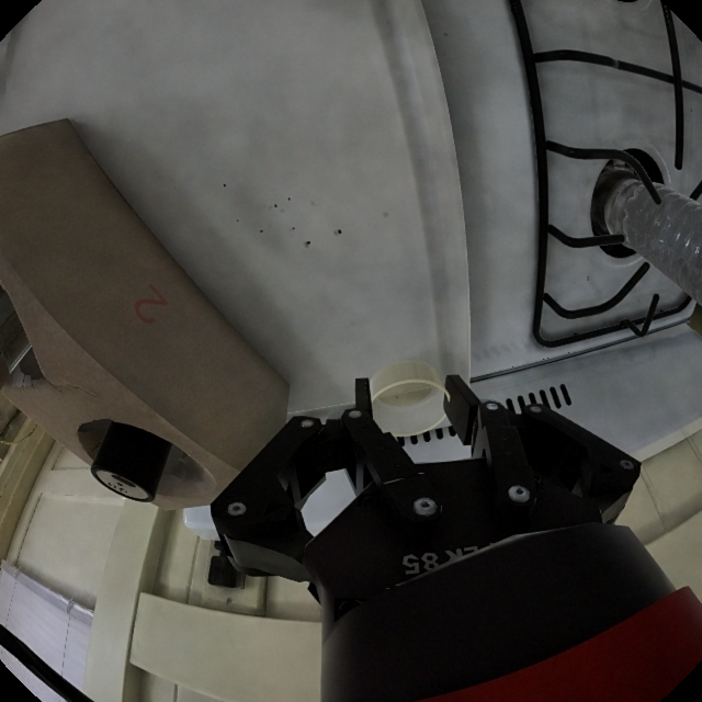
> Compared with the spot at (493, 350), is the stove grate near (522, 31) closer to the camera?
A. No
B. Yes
B
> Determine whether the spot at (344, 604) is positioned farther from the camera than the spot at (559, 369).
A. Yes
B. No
B
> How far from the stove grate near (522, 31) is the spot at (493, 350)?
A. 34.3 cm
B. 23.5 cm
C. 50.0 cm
B
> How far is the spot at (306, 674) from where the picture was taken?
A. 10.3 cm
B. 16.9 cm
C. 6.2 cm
B
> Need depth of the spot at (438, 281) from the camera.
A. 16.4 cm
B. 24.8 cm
A
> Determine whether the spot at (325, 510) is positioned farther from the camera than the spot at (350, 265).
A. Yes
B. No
A
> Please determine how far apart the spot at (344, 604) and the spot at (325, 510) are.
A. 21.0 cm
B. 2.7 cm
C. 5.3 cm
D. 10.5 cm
A
